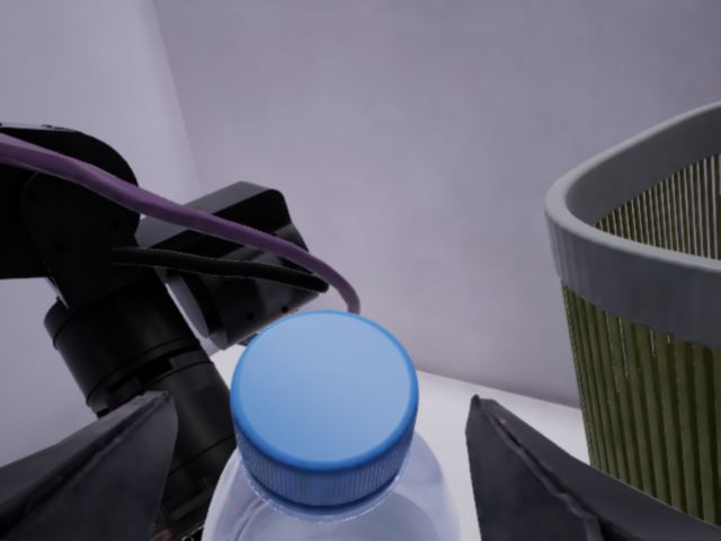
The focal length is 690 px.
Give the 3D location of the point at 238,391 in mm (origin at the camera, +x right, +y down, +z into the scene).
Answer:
(-20, 20, 114)

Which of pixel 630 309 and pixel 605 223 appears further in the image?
pixel 605 223

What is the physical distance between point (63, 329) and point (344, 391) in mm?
231

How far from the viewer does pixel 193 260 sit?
290mm

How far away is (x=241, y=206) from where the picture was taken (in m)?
0.33

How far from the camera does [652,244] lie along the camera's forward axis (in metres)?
0.33

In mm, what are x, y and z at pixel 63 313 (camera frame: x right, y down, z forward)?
(-132, 19, 306)

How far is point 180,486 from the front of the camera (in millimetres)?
283

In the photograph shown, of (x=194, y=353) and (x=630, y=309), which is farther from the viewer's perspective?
(x=194, y=353)

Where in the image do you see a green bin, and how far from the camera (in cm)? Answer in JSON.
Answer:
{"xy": [643, 283], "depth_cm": 19.8}

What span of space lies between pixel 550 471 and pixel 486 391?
0.62m

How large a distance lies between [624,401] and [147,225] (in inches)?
8.88

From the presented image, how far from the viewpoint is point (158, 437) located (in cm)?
13.4

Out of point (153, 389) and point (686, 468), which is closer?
point (686, 468)

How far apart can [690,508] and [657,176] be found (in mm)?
161

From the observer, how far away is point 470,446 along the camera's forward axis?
0.472 ft

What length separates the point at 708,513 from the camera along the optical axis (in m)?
0.22

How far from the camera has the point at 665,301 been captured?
194mm
